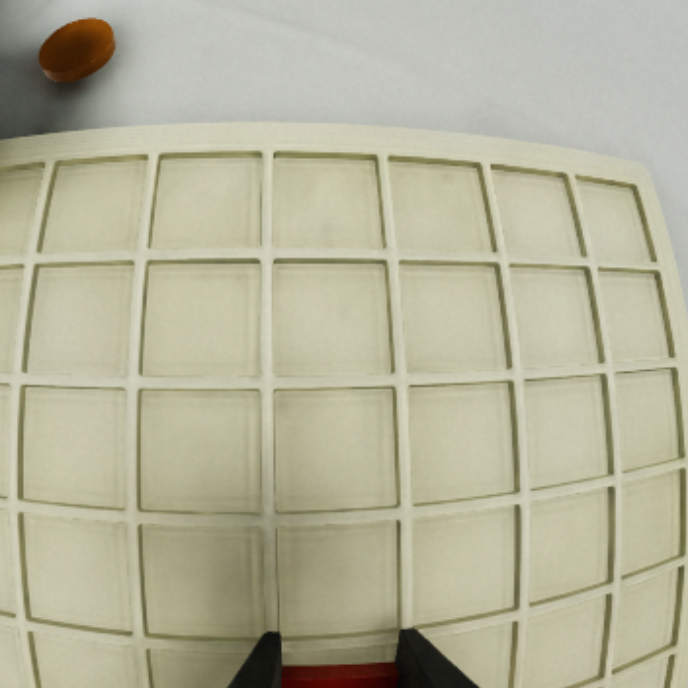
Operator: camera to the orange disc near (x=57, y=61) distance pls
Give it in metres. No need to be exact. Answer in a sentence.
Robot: The camera sees the orange disc near (x=57, y=61) at a depth of 0.11 metres.
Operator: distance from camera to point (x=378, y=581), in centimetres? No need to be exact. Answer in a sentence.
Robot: The camera sees point (x=378, y=581) at a depth of 10 centimetres.
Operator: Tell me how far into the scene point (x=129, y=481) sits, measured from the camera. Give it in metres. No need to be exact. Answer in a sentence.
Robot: The estimated depth of point (x=129, y=481) from the camera is 0.09 metres.
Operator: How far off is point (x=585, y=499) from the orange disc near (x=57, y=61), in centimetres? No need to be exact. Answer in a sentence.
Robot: A string stretched from the orange disc near (x=57, y=61) to point (x=585, y=499) would measure 19 centimetres.
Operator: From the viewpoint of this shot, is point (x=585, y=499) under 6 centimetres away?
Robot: no
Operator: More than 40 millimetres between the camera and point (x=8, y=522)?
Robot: yes
